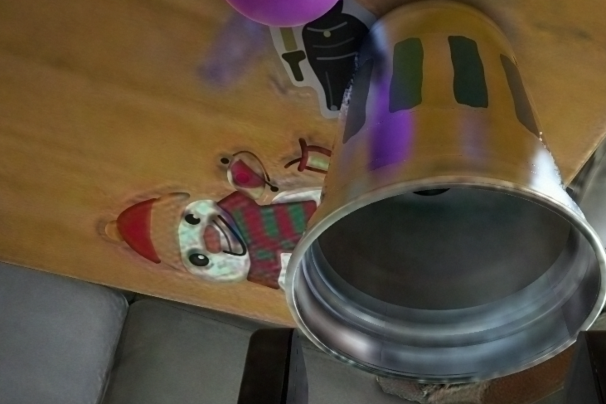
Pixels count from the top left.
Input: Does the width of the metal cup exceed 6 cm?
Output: yes
